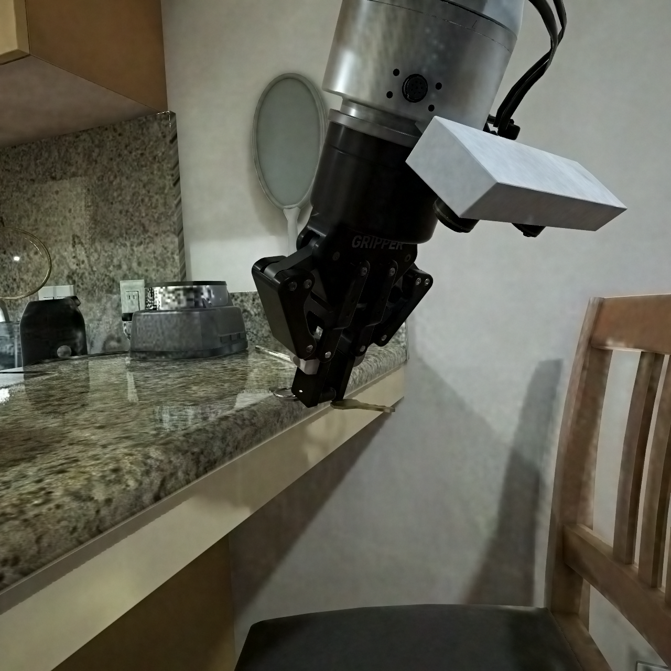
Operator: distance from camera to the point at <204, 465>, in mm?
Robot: roughly 347 mm
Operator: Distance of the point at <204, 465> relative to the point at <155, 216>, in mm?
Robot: roughly 823 mm
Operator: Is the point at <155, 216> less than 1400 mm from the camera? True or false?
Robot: true
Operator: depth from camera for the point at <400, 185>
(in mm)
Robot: roughly 249 mm
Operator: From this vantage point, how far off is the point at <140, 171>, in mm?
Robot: roughly 1047 mm
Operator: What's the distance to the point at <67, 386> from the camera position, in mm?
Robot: roughly 551 mm
